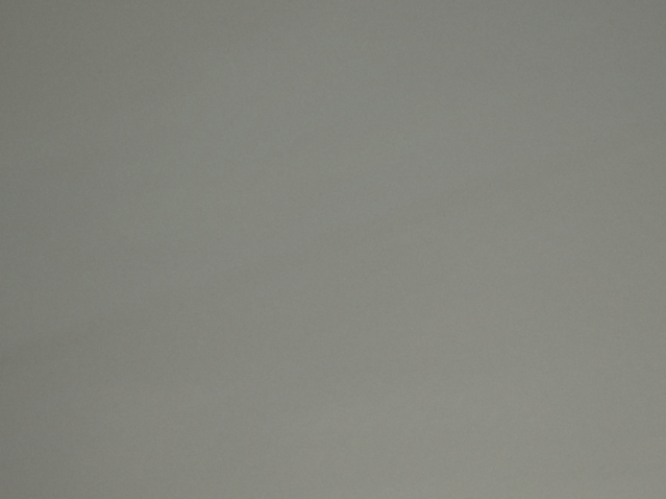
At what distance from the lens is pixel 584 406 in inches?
19.90

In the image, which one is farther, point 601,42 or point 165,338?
point 165,338

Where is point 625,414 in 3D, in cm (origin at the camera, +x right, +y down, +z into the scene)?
(3.9, 2.2, 51.0)

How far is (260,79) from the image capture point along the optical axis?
412 millimetres

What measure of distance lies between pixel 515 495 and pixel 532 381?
0.04 metres

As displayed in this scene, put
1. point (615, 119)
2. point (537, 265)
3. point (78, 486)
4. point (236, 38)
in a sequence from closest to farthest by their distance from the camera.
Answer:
point (236, 38) < point (615, 119) < point (537, 265) < point (78, 486)

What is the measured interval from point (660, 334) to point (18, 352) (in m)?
0.08

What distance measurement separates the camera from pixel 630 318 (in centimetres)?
48.3

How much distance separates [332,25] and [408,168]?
0.04 m

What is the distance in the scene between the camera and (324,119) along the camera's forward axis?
1.386 ft

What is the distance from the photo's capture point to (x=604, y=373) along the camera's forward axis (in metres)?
0.50

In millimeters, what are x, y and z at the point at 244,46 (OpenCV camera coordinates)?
(-9, -21, 405)

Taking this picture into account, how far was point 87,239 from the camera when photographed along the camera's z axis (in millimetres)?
439

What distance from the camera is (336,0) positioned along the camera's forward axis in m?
0.40

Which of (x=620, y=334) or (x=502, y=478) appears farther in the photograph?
(x=502, y=478)

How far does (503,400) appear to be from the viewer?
1.639ft

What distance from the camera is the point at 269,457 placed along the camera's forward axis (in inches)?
19.82

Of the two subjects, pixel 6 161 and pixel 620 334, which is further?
pixel 620 334

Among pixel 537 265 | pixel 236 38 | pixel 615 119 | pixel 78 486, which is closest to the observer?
pixel 236 38

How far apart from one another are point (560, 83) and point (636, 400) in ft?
0.30

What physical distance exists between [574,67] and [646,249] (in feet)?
0.16

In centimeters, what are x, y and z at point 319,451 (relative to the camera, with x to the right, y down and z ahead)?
(-0.2, 2.6, 50.5)
